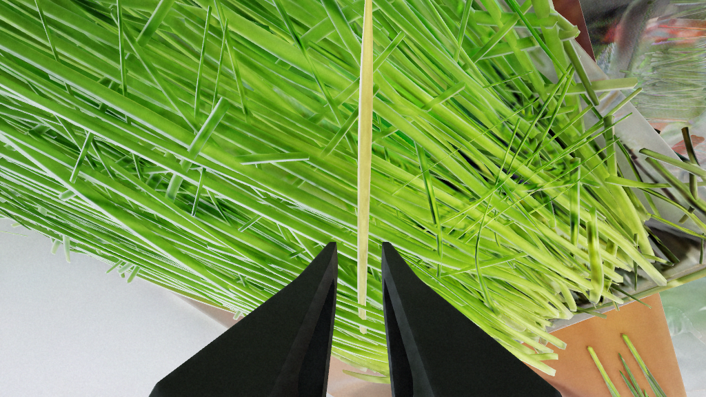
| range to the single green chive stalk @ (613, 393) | 326mm. |
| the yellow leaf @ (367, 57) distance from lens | 71mm. |
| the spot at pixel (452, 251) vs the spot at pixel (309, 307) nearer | The spot at pixel (309, 307). |
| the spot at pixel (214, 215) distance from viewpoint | 128mm. |
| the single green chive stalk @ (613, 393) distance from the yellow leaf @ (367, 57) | 471mm. |
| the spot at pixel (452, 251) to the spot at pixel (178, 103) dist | 126mm. |
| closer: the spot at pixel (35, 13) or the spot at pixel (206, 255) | The spot at pixel (35, 13). |
